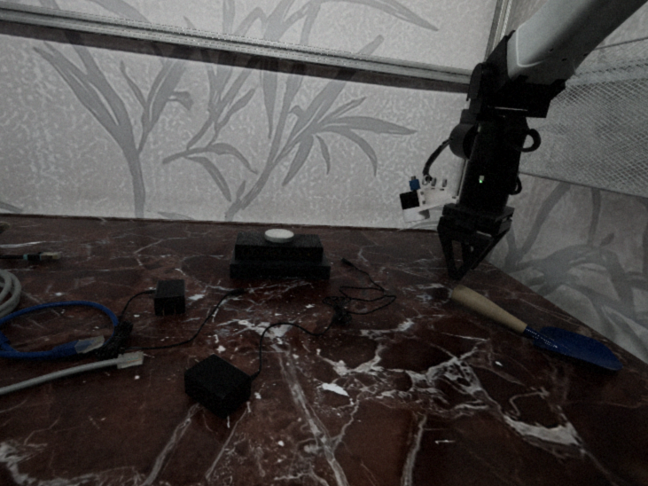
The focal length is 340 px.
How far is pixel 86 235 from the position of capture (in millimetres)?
650

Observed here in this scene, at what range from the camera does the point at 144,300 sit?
0.455 m

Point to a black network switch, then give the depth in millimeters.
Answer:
[252, 247], 540 millimeters

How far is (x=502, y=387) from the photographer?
36.1 cm

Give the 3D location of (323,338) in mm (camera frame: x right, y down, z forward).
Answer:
(-1, 115, 413)

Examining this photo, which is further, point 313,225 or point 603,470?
point 313,225

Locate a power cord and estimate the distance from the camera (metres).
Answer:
(341, 314), 0.441 metres

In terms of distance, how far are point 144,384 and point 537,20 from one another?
0.511m

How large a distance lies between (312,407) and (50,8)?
32.46 inches

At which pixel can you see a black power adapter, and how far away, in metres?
(208, 383), 0.292 metres

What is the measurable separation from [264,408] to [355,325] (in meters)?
0.172

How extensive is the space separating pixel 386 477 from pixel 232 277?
35.8 centimetres

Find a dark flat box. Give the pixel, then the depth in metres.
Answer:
(299, 269), 0.548 metres

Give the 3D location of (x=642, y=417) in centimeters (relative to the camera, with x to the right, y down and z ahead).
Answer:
(31.2, 17.1, 33.9)

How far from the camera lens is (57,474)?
0.235m

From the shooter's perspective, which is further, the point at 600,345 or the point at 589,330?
the point at 589,330

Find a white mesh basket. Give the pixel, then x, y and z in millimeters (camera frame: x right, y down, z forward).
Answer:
[646, 196], at (367, -53, 392)

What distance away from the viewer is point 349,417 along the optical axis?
306 mm

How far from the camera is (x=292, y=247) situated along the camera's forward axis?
549mm

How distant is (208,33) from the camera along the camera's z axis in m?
0.685

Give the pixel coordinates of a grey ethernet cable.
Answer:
[127, 358]

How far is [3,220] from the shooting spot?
685 millimetres

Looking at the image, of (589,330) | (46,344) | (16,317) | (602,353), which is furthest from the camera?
(589,330)
